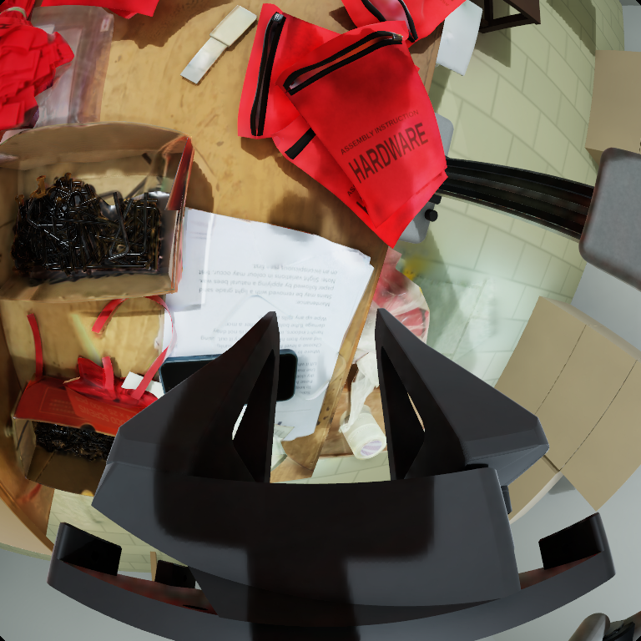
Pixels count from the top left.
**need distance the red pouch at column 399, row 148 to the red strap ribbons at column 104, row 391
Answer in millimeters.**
My estimate is 420 millimeters.

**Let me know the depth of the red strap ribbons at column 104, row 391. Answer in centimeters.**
30 centimeters or so.

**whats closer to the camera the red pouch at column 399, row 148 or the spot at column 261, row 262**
The red pouch at column 399, row 148 is the nearer one.

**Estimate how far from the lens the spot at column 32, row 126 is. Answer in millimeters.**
I'd estimate 143 millimeters.

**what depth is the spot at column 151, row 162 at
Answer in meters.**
About 0.23 meters from the camera.

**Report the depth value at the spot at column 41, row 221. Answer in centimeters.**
Roughly 20 centimeters.

